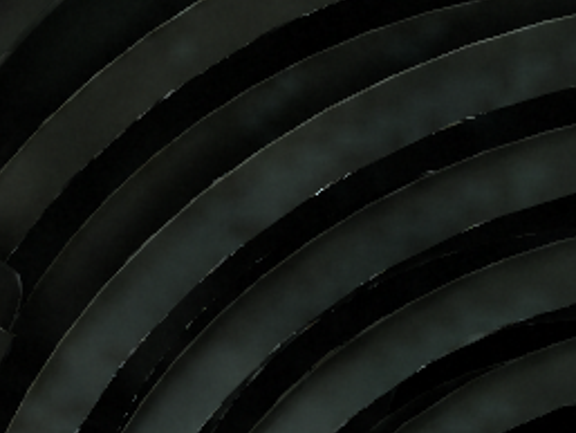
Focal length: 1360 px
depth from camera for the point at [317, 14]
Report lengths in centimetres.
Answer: 19.2
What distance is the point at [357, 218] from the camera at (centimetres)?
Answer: 14.8
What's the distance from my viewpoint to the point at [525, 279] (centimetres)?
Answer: 15.2
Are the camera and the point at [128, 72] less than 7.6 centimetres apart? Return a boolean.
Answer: False
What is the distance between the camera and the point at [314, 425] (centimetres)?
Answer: 15.6
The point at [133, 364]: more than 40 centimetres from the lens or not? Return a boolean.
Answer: False
